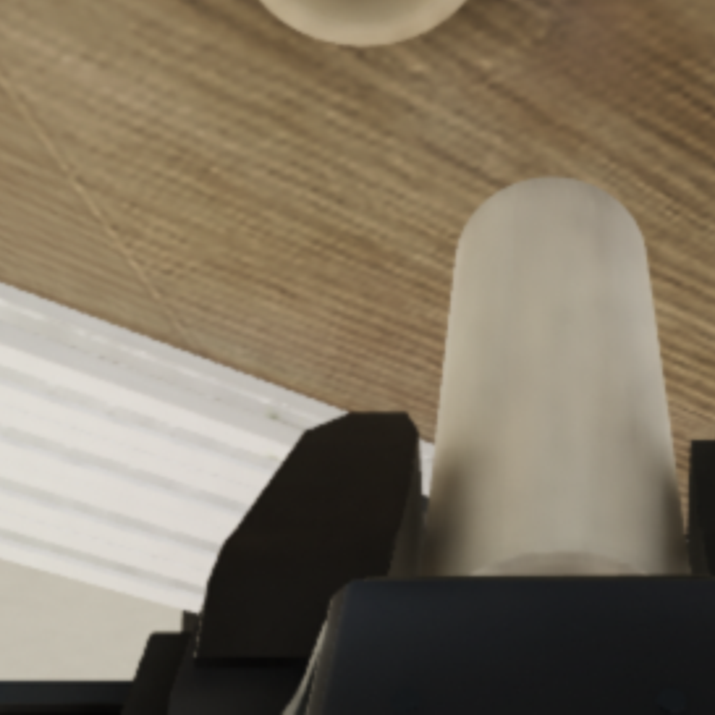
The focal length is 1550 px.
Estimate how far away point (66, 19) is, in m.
0.283
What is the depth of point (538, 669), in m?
0.096
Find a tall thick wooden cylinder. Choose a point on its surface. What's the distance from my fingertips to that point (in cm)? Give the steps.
Where the fingertips would meet: at (555, 492), depth ~ 17.7 cm
Tall thick wooden cylinder: at (564, 347), depth ~ 18.6 cm
Forward = object depth - fingertip depth = 18.6 - 17.7 = 0.9 cm
Right of the fingertips ~ 0.1 cm
Down from the fingertips ~ -1.6 cm
Distance = sqrt(forward**2 + right**2 + down**2) = sqrt(0.9**2 + 0.1**2 + (-1.6)**2) = 1.8 cm
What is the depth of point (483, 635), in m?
0.099
